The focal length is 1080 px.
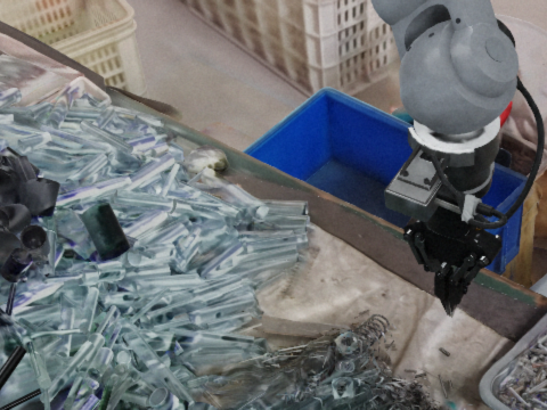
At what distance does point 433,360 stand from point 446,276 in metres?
0.112

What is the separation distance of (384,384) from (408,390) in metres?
0.043

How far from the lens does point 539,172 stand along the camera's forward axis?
1753 mm

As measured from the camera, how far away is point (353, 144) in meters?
1.819

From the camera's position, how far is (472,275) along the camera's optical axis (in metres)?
1.027

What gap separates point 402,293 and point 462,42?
410mm

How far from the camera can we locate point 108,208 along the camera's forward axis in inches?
44.96

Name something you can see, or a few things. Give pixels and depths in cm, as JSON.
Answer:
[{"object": "black cylinder", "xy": [107, 246], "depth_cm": 112.3}]

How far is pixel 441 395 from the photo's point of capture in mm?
1104

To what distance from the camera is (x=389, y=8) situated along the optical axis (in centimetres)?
93.3

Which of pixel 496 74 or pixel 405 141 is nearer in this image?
pixel 496 74

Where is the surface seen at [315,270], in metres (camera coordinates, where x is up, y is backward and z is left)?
(-0.076, -1.248, -0.048)

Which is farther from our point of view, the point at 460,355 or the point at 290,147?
the point at 290,147

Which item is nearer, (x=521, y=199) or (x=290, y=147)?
(x=521, y=199)

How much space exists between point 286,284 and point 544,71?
924mm

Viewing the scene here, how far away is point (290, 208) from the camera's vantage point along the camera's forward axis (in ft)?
4.271

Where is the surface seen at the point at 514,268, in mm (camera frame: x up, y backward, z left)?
(-107, -1829, -408)

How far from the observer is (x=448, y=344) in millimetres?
1148
